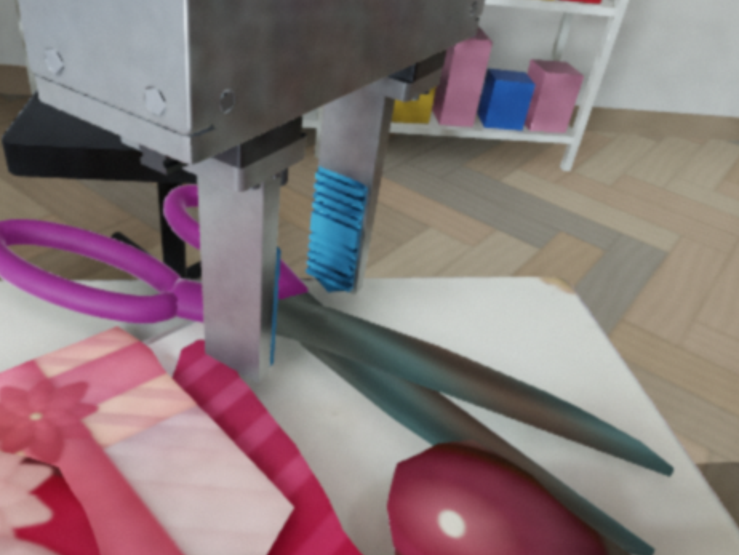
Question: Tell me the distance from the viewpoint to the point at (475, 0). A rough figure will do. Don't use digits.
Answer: Eight inches

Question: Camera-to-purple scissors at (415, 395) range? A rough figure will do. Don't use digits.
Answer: Eight inches

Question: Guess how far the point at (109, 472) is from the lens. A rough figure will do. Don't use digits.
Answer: Seven inches

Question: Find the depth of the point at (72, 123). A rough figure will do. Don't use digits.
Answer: Forty-one inches

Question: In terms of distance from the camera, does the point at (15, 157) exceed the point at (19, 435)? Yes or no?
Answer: Yes

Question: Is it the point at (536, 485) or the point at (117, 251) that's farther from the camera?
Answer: The point at (117, 251)

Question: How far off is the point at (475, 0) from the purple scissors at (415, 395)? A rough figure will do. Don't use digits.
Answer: Five inches

